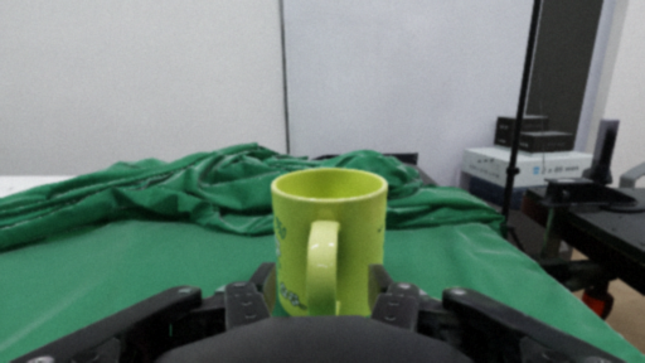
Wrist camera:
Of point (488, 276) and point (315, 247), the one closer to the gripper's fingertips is point (315, 247).
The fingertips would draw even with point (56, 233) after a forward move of 20.0cm.
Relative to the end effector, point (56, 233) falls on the left.
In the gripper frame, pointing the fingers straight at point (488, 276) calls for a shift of 14.1cm to the right and 3.0cm down.
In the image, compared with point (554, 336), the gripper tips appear higher.
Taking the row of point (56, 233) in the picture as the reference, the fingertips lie below it.
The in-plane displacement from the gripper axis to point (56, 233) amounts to 30.4cm to the left and 1.1cm down.
